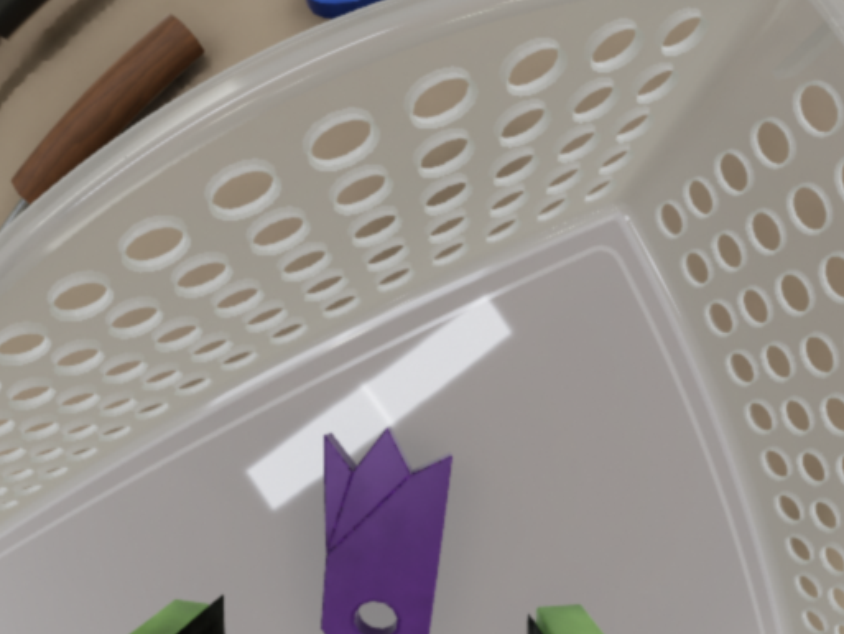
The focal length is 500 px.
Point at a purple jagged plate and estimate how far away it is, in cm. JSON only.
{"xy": [402, 534], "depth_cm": 10.1}
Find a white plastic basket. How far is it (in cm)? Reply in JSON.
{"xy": [578, 340], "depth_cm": 10.9}
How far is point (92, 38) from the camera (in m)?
0.117
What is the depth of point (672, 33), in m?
0.113
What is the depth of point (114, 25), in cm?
11.6
